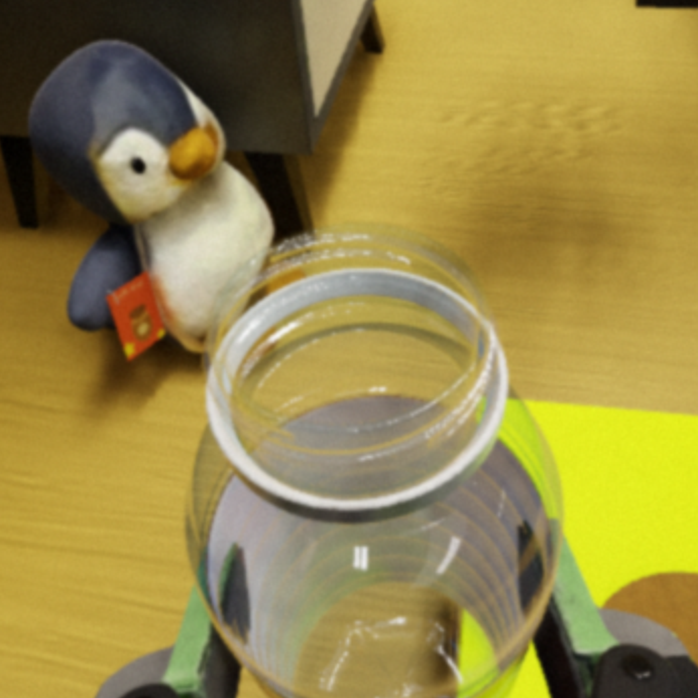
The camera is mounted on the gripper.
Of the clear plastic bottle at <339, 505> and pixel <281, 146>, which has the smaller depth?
The clear plastic bottle at <339, 505>.
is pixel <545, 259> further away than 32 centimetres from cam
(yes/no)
Yes.
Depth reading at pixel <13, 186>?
61.3 centimetres.
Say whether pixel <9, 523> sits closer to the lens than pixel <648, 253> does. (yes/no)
Yes.
